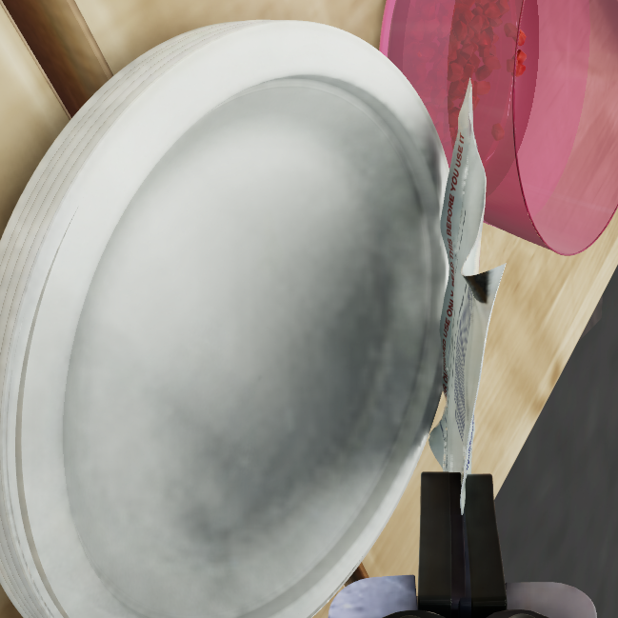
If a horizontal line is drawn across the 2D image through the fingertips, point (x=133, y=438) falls above it.
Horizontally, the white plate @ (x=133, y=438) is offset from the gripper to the left.
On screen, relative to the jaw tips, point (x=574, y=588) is lower.
